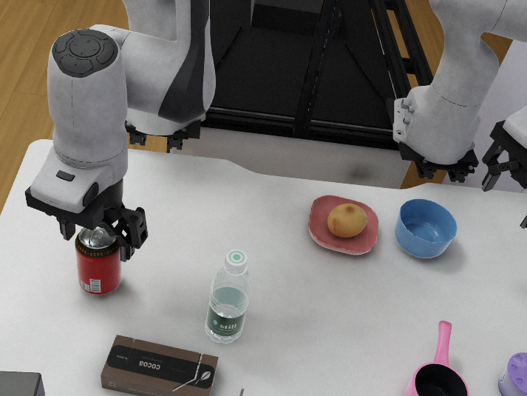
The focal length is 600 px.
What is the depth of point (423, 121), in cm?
123.1
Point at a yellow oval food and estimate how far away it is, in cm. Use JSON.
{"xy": [352, 222], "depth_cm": 108.6}
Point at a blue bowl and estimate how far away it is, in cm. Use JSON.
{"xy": [426, 232], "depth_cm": 117.2}
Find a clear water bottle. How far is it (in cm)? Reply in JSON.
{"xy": [233, 306], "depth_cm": 84.3}
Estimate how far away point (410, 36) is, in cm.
166.1
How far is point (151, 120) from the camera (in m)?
1.134
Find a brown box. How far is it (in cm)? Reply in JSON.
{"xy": [147, 377], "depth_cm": 82.0}
